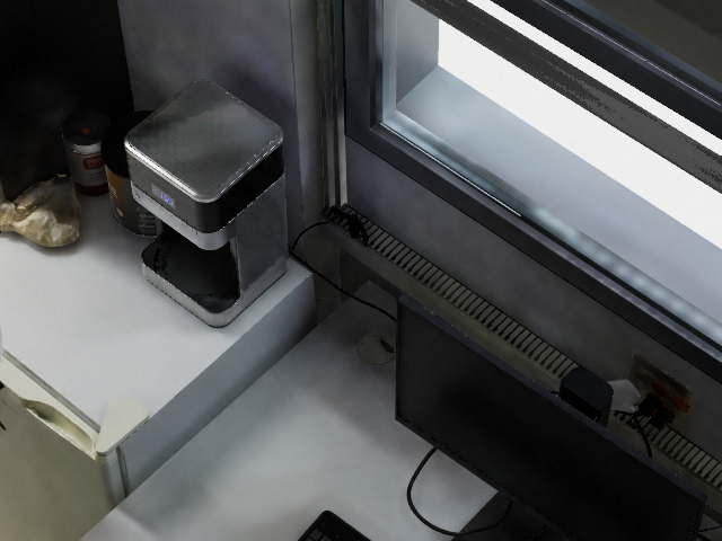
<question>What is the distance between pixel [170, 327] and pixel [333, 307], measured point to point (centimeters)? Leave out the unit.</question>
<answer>49</answer>
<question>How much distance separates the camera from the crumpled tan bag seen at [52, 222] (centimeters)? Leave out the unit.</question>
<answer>341</answer>
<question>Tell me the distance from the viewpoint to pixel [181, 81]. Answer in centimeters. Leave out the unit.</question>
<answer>342</answer>
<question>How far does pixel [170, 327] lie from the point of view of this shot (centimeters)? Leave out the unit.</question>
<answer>334</answer>
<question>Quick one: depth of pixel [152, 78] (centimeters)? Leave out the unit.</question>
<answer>349</answer>
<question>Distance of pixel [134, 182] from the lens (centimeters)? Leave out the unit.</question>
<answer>317</answer>
